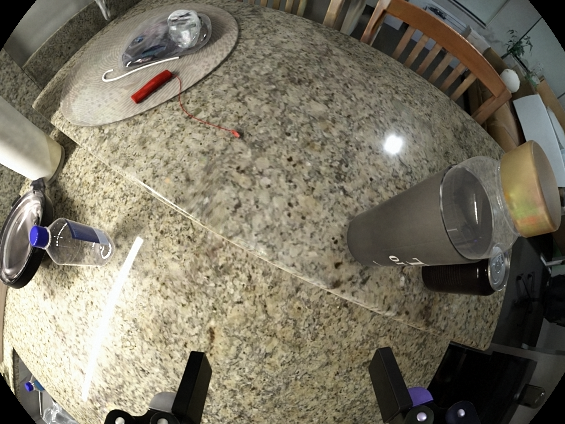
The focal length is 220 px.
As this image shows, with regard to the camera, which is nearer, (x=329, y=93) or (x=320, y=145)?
(x=320, y=145)

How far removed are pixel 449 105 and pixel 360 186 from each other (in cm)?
35.2

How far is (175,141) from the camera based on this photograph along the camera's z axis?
0.277 meters

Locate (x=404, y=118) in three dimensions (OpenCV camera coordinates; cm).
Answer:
(21.6, -16.6, 33.3)

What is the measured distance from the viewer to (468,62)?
14.75 inches

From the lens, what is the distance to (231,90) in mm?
306

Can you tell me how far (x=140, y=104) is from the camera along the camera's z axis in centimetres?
28.0

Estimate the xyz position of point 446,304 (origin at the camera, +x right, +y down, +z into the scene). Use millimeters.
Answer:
(259, 147, 267)

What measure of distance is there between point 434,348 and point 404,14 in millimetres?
843

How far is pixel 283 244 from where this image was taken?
0.263 meters

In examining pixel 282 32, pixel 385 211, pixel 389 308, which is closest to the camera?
pixel 385 211

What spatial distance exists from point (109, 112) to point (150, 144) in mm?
125

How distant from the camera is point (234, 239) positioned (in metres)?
0.259

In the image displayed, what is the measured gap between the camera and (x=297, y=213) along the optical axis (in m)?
0.273

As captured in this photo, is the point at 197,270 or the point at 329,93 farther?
the point at 197,270

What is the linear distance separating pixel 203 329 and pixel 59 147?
1.828 feet

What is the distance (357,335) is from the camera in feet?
1.166
